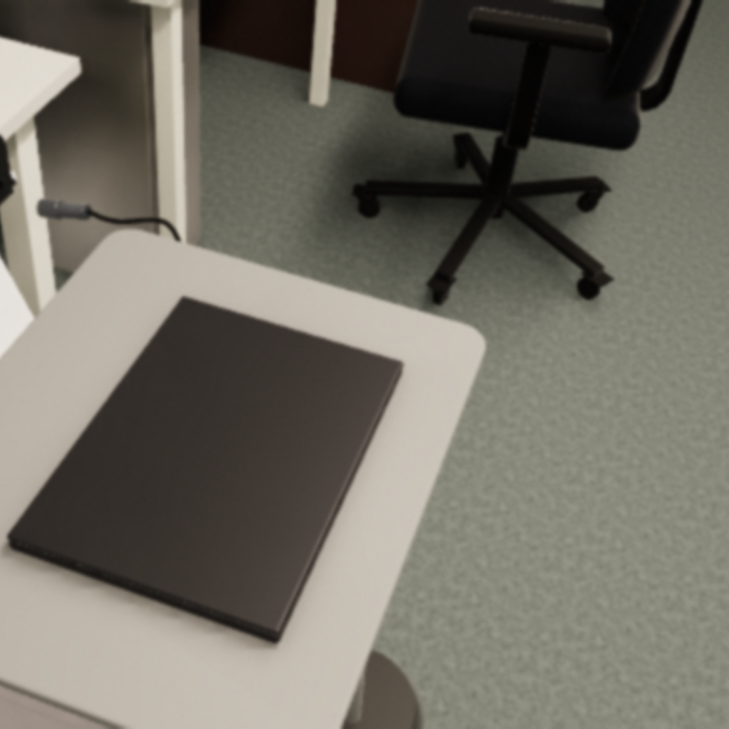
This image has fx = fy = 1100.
The width of the laptop seen at 194,431 is 23 centimetres.
The camera is separated from the laptop seen at 194,431 by 95 centimetres.
